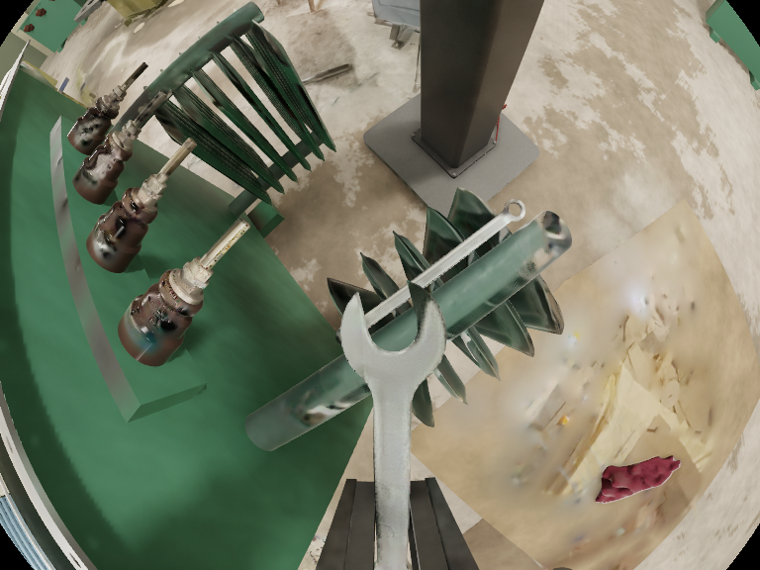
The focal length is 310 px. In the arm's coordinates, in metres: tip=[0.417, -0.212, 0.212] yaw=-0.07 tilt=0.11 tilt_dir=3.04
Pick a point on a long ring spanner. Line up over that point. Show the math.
Long ring spanner: at (439, 268)
Where the gripper would land: (406, 385)
Gap right in the picture ≈ 0.031 m
Gap up in the picture ≈ 0.114 m
Picture right, in the arm's axes = (cos(yaw), sin(yaw)) = (cos(-0.07), sin(-0.07)) = (0.998, -0.070)
Picture up, in the arm's axes = (-sin(yaw), cos(yaw)) = (0.070, 0.998)
Move = gap right × picture right + gap up × picture up = 0.031 × (0.998, -0.070) + 0.114 × (0.070, 0.998) = (0.039, 0.112) m
Target = tip + move = (0.417, -0.212) + (0.039, 0.112) = (0.456, -0.100) m
Distance to move = √(0.039² + 0.112²) = 0.119 m
Lined up before moving (within 0.02 m)? 0.119 ≥ 0.02, so no
